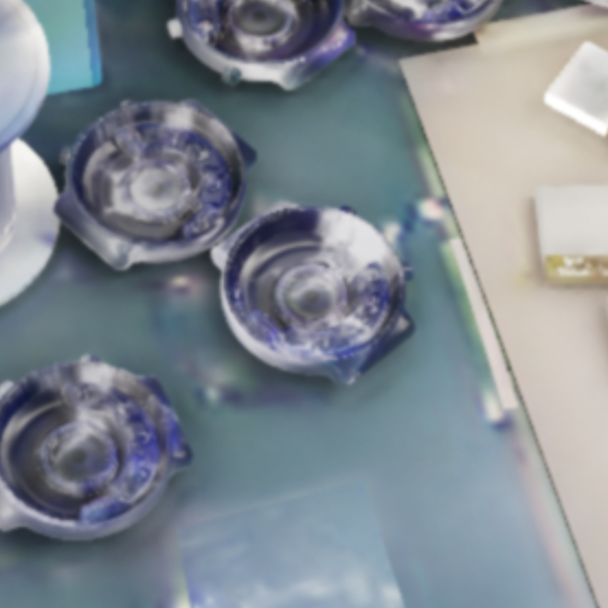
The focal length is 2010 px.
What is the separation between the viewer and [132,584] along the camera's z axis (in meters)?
0.453

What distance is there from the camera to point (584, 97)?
1.717 feet

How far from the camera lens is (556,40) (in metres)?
0.542

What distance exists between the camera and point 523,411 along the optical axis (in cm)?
48.4

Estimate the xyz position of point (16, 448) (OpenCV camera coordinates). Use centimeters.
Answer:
(-6.7, 3.4, 46.6)

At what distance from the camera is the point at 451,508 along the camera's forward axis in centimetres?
46.9

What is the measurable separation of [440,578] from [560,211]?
10.2cm

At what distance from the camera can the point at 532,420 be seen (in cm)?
48.0

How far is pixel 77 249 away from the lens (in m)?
0.499

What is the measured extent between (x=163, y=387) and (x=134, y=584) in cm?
4.8

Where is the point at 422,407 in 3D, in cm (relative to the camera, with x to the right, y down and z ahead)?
(2.8, 2.5, 48.2)

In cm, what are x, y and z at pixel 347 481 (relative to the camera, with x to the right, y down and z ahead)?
(1.0, 4.2, 47.0)

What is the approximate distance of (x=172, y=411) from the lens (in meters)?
0.467

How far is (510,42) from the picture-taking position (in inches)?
21.25

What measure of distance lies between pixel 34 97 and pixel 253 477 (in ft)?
0.332
